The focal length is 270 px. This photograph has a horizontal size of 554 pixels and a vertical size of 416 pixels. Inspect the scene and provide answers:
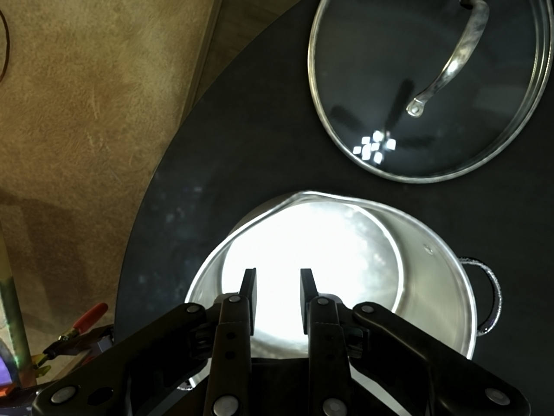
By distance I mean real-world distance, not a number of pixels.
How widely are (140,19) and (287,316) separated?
3.601 feet

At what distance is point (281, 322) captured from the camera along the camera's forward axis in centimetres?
34.7

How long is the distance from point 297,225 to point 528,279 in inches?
11.84

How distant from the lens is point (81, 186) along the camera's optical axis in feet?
3.468

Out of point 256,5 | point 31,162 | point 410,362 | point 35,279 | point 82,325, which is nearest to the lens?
point 410,362

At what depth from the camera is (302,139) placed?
30.7cm

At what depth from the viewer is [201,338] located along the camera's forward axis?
4.48 inches

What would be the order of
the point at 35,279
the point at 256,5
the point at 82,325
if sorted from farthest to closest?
the point at 35,279, the point at 256,5, the point at 82,325

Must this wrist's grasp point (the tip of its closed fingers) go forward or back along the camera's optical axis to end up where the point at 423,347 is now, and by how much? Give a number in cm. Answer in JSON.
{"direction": "back", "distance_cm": 7.6}

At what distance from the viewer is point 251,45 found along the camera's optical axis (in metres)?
0.287

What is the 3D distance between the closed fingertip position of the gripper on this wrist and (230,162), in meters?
0.181

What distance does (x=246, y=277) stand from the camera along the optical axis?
0.498 ft

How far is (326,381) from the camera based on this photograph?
0.244 ft

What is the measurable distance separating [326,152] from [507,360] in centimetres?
37.2

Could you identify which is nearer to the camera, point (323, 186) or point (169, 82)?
point (323, 186)

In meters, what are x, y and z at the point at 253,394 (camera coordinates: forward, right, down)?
(0.078, -0.007, 0.053)

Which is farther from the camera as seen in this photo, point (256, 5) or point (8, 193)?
point (8, 193)

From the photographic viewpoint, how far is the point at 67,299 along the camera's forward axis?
3.791ft

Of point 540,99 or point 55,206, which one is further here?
point 55,206

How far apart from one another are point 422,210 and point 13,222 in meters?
1.438

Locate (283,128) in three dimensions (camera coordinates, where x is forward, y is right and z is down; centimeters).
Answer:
(30.4, 0.7, -8.9)

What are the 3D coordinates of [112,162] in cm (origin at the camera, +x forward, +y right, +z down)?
(103.9, -62.5, -17.4)

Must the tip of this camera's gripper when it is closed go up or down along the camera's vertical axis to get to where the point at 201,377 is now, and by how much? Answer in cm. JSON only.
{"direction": "down", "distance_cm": 10.9}

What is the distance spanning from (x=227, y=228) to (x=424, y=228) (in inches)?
8.22

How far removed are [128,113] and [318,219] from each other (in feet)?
3.196

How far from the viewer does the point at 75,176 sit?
1.049 m

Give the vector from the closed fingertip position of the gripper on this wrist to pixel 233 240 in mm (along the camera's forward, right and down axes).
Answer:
(49, -36, -20)
